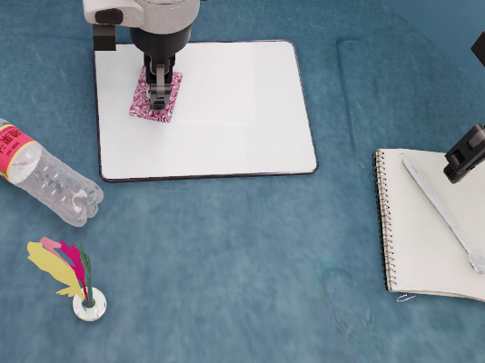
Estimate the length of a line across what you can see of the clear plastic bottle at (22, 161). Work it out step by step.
Physical size ≈ 6.1 cm
Edge pixels: (9, 181), (37, 142)
Size in the image = sqrt((37 - 9)^2 + (181 - 142)^2) = 48 px
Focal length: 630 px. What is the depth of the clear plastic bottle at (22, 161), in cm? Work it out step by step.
Distance = focal length * physical size / size in the image = 630 * 6.1 / 48 = 80.1 cm
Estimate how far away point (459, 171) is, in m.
0.68
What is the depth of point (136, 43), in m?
0.74
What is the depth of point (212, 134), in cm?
87.0
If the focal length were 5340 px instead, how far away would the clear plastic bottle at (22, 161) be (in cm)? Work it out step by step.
Distance = focal length * physical size / size in the image = 5340 * 6.1 / 48 = 678.6 cm
